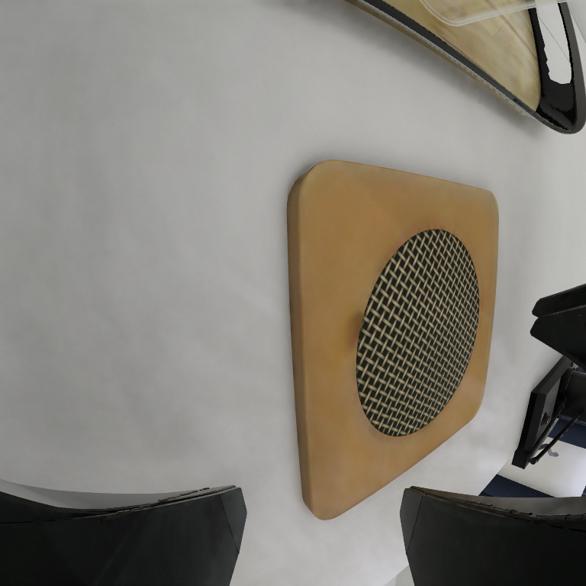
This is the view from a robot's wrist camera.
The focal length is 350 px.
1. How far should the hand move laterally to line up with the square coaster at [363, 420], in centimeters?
right 1.6cm
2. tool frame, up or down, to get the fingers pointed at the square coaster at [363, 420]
down
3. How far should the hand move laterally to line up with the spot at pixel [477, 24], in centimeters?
right 9.7cm
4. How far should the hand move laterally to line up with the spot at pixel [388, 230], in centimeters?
right 2.5cm
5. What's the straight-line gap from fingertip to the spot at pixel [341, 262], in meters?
0.071m
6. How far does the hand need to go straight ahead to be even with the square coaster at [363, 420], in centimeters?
5.5cm
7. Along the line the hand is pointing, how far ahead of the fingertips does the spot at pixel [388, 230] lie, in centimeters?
6.9cm
